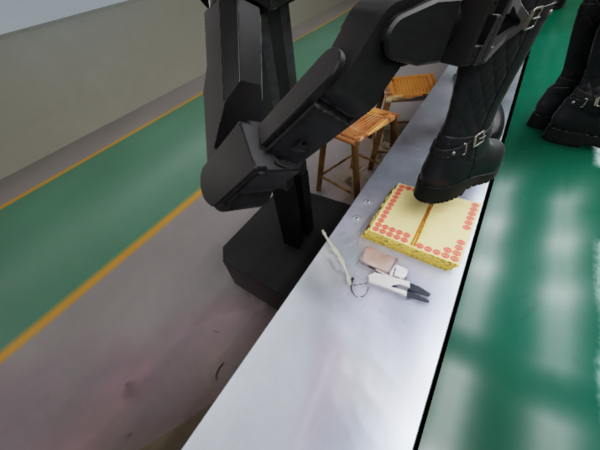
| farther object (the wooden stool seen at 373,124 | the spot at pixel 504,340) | The wooden stool seen at 373,124 |
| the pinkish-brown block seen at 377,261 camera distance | 52.4 cm |
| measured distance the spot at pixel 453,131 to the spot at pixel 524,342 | 33.5 cm |
